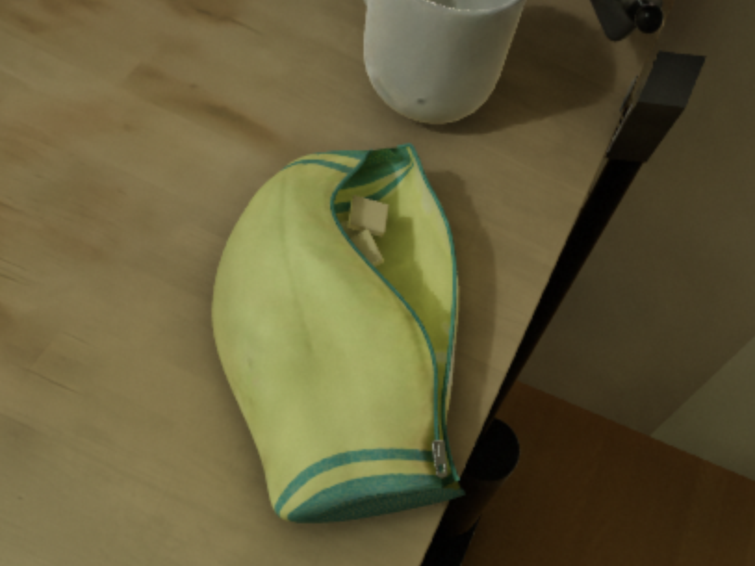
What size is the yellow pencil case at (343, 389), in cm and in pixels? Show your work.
True size: about 18.0 cm
Opposite edges: (320, 152), (356, 519)
Size in pixels = sqrt((356 - 320)^2 + (519 - 152)^2) = 369 px
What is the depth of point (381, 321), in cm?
39.4
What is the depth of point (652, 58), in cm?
86.0
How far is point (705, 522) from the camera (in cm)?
145.9
